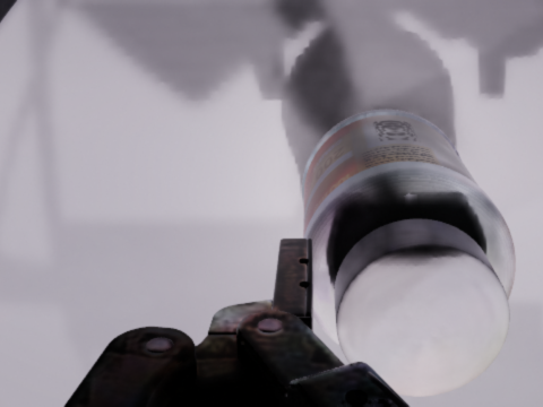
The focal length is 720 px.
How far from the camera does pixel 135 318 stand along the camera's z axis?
0.28m

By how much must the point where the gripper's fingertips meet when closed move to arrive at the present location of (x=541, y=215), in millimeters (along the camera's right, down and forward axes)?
(56, -11, 82)

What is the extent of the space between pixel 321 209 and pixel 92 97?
104 millimetres

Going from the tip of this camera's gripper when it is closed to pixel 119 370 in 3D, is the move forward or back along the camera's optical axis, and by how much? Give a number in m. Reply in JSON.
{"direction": "back", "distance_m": 0.061}

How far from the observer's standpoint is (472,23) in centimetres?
23.3

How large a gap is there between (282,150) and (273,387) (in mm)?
149

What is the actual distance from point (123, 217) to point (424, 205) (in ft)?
0.41

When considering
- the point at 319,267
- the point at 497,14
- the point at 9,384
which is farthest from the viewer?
the point at 9,384

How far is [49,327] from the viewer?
0.917 feet

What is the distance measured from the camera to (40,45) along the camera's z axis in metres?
0.24

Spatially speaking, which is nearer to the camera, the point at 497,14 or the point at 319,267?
the point at 319,267

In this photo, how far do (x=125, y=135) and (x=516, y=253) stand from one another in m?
0.15

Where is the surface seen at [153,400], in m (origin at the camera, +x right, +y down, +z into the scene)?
(-0.017, 0.029, 0.108)

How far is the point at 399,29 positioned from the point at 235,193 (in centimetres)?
7.9

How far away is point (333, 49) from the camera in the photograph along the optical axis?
0.780ft

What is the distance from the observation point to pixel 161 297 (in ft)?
0.90

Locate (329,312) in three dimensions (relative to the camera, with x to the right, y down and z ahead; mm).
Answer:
(15, 28, 185)

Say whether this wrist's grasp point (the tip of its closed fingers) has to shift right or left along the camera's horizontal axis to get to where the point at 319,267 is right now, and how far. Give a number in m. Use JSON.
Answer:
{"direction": "left", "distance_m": 0.029}

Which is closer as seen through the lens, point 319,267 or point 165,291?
point 319,267

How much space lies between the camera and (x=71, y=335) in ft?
0.92

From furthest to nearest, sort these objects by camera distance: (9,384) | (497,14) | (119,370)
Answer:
1. (9,384)
2. (497,14)
3. (119,370)

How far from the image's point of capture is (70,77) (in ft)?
0.81

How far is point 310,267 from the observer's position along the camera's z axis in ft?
0.49

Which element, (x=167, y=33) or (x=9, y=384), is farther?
(x=9, y=384)

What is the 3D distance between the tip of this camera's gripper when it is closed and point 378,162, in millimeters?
34

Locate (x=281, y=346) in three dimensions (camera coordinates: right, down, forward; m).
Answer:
(0.002, 0.023, 0.117)

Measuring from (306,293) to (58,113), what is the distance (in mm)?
144
